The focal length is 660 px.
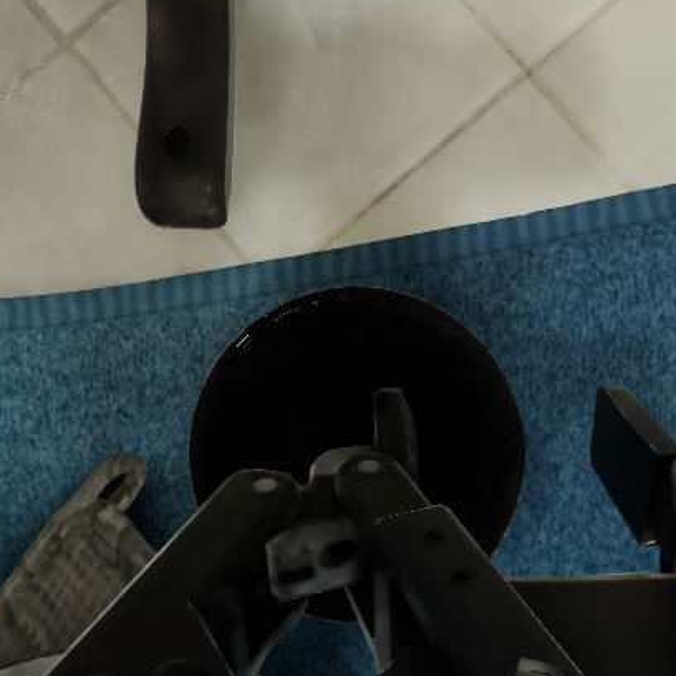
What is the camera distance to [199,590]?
8.9cm

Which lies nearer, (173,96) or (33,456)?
(173,96)

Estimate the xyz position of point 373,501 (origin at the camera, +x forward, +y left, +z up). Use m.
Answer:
(0.108, -0.006, -0.027)

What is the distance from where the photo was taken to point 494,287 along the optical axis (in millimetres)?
214

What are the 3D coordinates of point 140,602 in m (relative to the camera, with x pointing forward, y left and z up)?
(0.088, 0.026, -0.035)

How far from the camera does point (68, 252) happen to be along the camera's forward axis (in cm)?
23.5

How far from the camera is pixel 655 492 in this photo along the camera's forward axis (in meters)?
0.126

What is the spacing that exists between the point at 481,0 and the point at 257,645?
0.687 ft

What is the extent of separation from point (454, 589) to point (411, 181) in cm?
16.5

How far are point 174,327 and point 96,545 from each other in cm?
7.3

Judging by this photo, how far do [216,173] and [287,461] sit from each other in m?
0.090

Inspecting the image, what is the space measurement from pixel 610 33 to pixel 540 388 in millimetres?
118

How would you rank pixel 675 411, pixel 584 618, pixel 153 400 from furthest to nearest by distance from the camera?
pixel 153 400
pixel 675 411
pixel 584 618

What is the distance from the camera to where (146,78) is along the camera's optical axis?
18.0cm

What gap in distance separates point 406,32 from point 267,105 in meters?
0.052

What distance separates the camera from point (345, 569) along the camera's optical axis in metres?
0.118

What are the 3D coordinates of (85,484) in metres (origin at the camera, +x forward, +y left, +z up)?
(0.219, 0.081, -0.048)

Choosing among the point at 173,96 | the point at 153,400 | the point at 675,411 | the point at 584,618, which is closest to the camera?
the point at 584,618

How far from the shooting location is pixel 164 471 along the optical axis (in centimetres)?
22.2

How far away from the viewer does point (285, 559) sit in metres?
0.113

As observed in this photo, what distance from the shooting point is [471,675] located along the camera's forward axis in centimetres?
6.9
